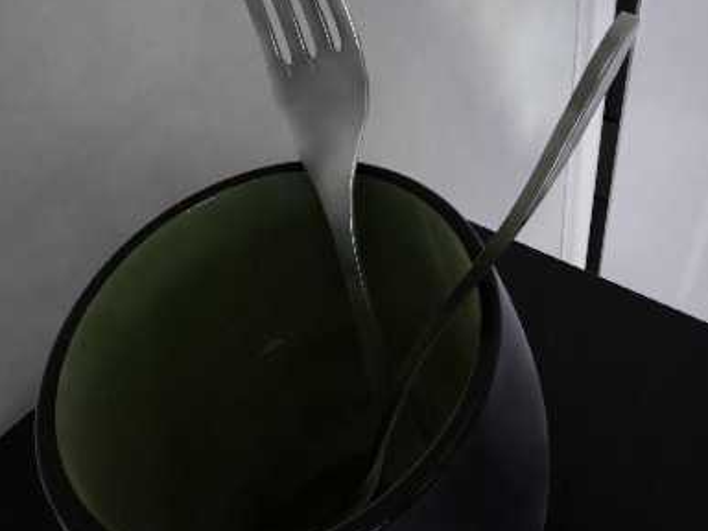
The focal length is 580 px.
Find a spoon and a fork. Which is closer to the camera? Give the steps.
Spoon: pixel (321, 491), depth ≈ 17.6 cm
Fork: pixel (314, 91), depth ≈ 13.2 cm
Depths: 13.2 < 17.6
Answer: fork
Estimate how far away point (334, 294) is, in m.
0.18
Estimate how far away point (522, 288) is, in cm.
23.3
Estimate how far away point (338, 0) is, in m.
0.12
